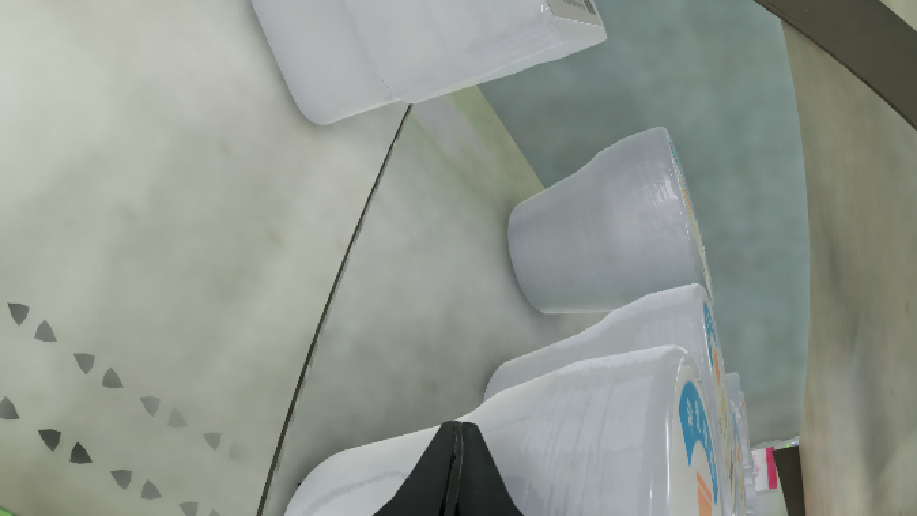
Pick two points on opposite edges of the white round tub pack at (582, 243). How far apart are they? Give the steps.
True size ≈ 13.9 cm
Edge pixels: (513, 263), (694, 213)
Size in pixels = √((694 - 513)² + (263 - 213)²) = 188 px
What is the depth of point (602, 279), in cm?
32.8
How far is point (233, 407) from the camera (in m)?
0.148
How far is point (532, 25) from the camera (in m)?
0.145
